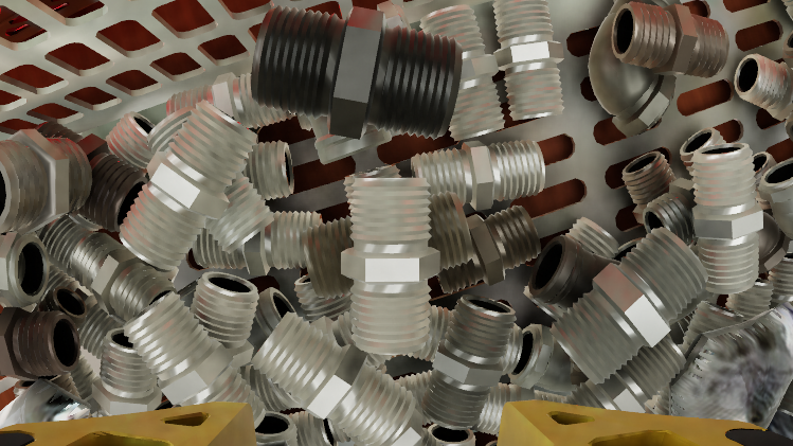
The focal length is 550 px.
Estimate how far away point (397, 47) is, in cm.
12.0
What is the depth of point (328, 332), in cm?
15.3
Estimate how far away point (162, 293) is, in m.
0.161
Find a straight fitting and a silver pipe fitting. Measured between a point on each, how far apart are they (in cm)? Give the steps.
Straight fitting: pixel (357, 50), depth ≈ 11.8 cm
Silver pipe fitting: pixel (383, 280), depth ≈ 12.3 cm
Offset in the image plane ≈ 5.2 cm
Depth offset = 12.3 − 11.8 = 0.5 cm
Straight-line distance = √(offset in the image plane² + depth offset²) = √(5.2² + 0.5²) = 5.2 cm
